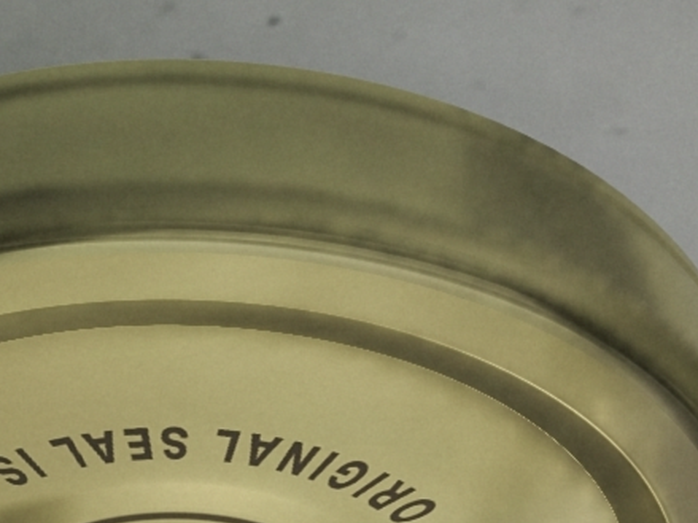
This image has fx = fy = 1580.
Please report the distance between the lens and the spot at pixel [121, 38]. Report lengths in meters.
0.173 m

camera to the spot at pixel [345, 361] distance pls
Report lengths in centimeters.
7.4 cm

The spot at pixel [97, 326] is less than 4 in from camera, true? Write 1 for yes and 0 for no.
1

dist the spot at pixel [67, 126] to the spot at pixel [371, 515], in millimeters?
28 mm

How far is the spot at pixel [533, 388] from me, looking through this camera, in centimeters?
7.5 cm

